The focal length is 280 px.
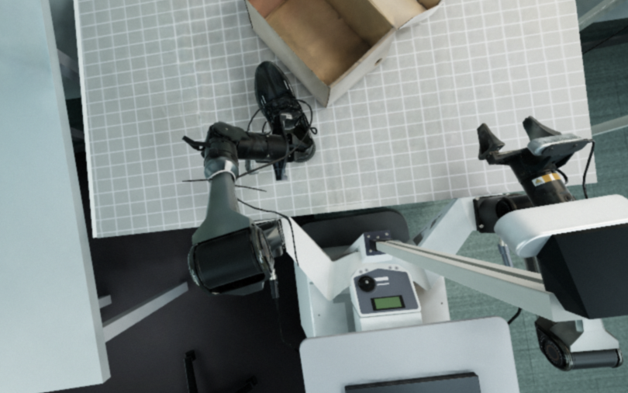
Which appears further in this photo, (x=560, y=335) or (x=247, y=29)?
(x=247, y=29)

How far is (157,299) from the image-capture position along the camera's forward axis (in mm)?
1161

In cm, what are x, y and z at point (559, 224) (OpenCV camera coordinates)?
(15.9, 1.9, 19.6)

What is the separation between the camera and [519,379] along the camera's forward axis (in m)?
1.499

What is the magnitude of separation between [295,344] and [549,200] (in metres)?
1.327

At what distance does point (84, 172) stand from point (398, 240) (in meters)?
1.772

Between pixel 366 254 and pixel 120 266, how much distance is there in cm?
145.5

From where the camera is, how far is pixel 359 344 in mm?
695

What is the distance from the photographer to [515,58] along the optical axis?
0.820 m

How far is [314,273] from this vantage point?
81.3 centimetres

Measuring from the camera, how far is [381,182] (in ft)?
2.583

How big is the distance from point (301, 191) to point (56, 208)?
73.3cm

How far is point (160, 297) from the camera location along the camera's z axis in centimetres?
119.5

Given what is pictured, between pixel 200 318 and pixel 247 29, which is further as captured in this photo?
pixel 200 318

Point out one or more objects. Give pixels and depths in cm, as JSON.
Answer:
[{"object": "brown cardboard shoe box", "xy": [321, 22], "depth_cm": 80.9}]

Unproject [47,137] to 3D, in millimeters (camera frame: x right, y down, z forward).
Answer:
(-803, -175, 767)

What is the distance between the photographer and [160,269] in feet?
4.832

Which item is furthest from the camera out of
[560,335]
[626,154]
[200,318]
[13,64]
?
[626,154]
